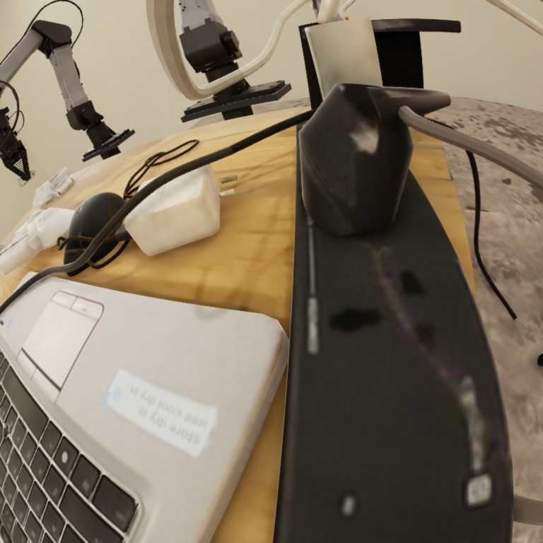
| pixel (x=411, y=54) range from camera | 15.3 centimetres |
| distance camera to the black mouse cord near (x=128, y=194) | 26.8 centimetres |
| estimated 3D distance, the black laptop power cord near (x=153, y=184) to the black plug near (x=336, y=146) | 11.8 centimetres |
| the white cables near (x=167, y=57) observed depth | 4.1 centimetres |
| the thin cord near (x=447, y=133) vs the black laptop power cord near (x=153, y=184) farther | the black laptop power cord |
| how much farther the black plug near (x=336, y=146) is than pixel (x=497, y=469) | 4.3 centimetres |
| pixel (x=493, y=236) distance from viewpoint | 33.6 centimetres |
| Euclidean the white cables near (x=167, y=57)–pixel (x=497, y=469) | 11.5 centimetres |
